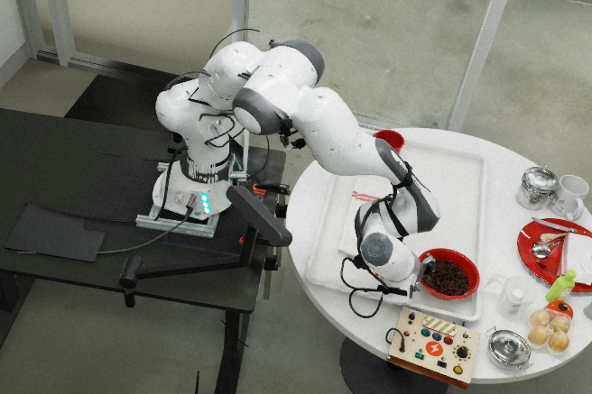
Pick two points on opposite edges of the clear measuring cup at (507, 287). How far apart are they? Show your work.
True span ~ 11.2 cm
Edges: (497, 273), (525, 310)
Apparent span = sqrt((525 - 497)**2 + (310 - 273)**2) = 46 px
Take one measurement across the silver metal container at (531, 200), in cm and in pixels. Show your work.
True span ~ 8.9 cm
Edges: (517, 191), (547, 202)
Apparent span = sqrt((547 - 517)**2 + (202 - 191)**2) = 32 px
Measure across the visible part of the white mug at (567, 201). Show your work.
True span ~ 12.5 cm
Edges: (560, 217), (580, 177)
Apparent span = sqrt((580 - 560)**2 + (217 - 177)**2) = 45 px
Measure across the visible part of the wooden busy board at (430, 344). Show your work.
True span ~ 19.5 cm
Edges: (394, 333), (475, 359)
Apparent span = sqrt((475 - 394)**2 + (359 - 333)**2) = 85 px
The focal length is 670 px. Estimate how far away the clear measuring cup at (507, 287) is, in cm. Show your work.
Depth = focal length * true span / apparent span = 670 * 11.2 / 46 = 163.1 cm
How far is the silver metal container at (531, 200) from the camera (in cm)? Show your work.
Depth = focal length * true span / apparent span = 670 * 8.9 / 32 = 186.3 cm
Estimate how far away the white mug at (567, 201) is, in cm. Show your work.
Depth = focal length * true span / apparent span = 670 * 12.5 / 45 = 186.1 cm
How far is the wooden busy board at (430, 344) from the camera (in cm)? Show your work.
Depth = focal length * true span / apparent span = 670 * 19.5 / 85 = 153.7 cm
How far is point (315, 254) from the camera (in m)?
1.782
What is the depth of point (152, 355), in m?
2.404
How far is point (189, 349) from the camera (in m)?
2.429
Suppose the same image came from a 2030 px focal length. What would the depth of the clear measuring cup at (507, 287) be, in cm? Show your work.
Depth = focal length * true span / apparent span = 2030 * 11.2 / 46 = 494.3 cm
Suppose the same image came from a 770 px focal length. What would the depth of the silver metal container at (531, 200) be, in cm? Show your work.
Depth = focal length * true span / apparent span = 770 * 8.9 / 32 = 214.2 cm
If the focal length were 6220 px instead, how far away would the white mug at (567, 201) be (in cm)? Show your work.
Depth = focal length * true span / apparent span = 6220 * 12.5 / 45 = 1727.8 cm
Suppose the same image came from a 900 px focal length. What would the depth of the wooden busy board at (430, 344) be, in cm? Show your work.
Depth = focal length * true span / apparent span = 900 * 19.5 / 85 = 206.5 cm
